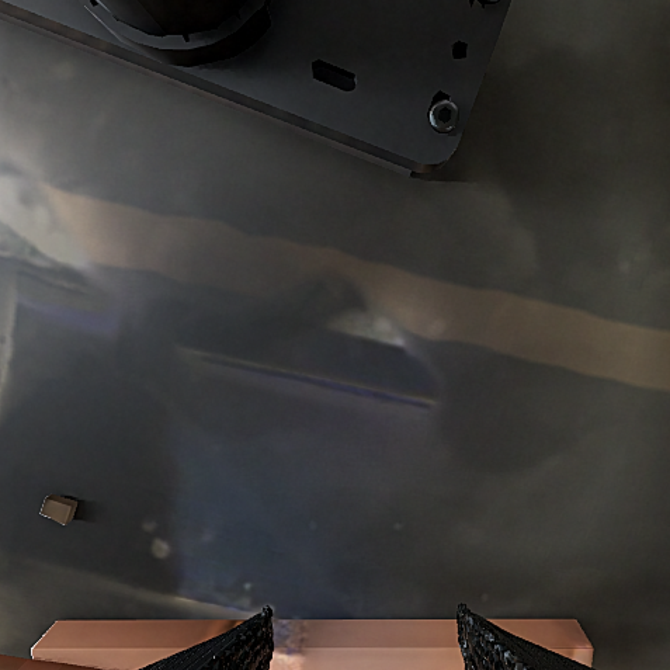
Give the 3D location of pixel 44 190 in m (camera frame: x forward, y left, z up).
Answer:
(0.155, 0.116, 0.059)

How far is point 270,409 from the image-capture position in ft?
0.530

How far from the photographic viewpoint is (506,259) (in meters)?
0.142

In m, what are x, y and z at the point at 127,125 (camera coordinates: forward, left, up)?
(0.148, 0.080, 0.082)

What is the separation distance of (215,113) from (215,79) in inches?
1.12

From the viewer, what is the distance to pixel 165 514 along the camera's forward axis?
17.5 centimetres

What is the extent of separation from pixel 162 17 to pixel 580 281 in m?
0.168

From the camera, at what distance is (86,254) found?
6.22 inches

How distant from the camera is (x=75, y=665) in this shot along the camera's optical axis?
0.174m

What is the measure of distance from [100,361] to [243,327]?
6.5 centimetres

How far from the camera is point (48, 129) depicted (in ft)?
0.496

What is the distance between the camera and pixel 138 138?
0.486ft

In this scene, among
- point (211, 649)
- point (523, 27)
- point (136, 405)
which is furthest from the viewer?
point (136, 405)

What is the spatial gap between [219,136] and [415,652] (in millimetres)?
239

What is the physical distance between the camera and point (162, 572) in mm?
180

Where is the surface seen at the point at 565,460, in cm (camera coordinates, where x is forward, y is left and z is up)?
(15.3, -10.7, -5.8)

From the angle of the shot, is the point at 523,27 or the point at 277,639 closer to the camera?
the point at 523,27

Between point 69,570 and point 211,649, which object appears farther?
point 69,570

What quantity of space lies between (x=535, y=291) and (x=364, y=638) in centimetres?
17.8

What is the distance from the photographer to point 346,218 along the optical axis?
0.145 meters

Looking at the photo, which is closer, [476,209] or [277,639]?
[476,209]

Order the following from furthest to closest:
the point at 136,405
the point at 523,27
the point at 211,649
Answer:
the point at 136,405
the point at 523,27
the point at 211,649

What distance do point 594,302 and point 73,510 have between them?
0.830ft
